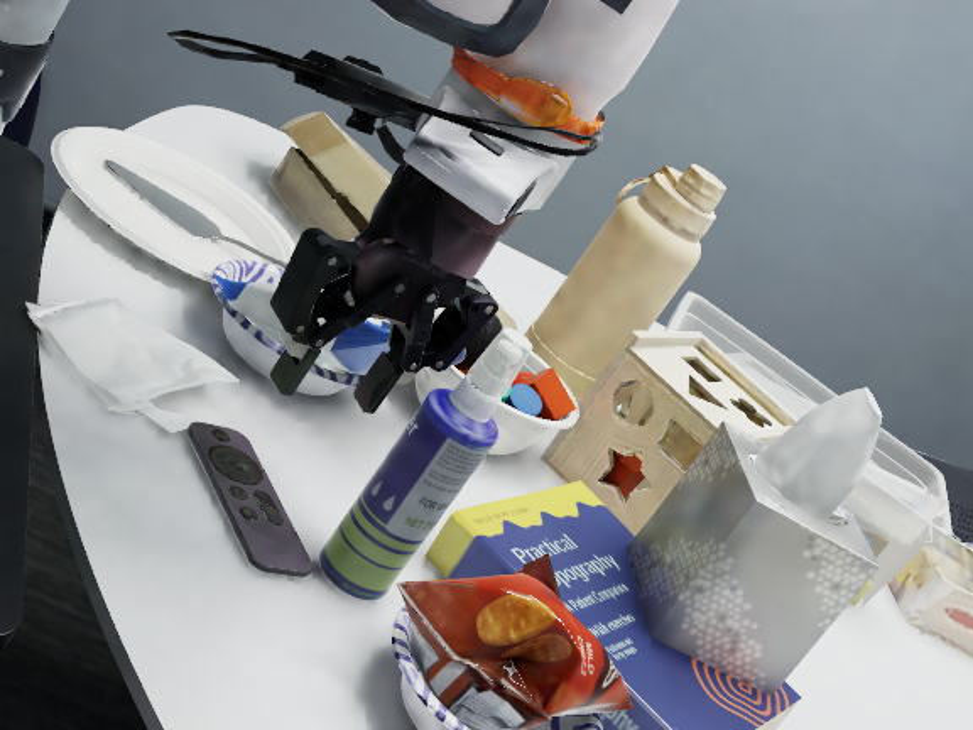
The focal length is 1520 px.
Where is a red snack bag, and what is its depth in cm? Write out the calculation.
Pixel: (504, 644)
Endpoints: (417, 664), (589, 631)
Span in the image = sqrt((589 - 417)**2 + (664 - 631)**2) = 175 px
Real span ~ 10.1 cm
Depth = focal length * real span / span in the image = 1520 * 10.1 / 175 = 87.7 cm
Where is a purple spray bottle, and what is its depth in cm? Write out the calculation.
Pixel: (450, 450)
Endpoints: (341, 590), (482, 388)
Span in the image = sqrt((482 - 341)**2 + (590 - 388)**2) = 246 px
Real span ~ 16.0 cm
Depth = focal length * real span / span in the image = 1520 * 16.0 / 246 = 98.9 cm
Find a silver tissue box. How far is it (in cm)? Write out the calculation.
Pixel: (776, 577)
Endpoints: (662, 503), (827, 629)
Span in the image = sqrt((827 - 662)**2 + (629 - 503)**2) = 208 px
Real span ~ 15.3 cm
Depth = focal length * real span / span in the image = 1520 * 15.3 / 208 = 111.8 cm
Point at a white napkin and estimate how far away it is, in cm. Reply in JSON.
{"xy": [119, 343], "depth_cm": 102.2}
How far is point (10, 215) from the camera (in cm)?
109.5
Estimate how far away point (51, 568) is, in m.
2.068
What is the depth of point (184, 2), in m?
2.631
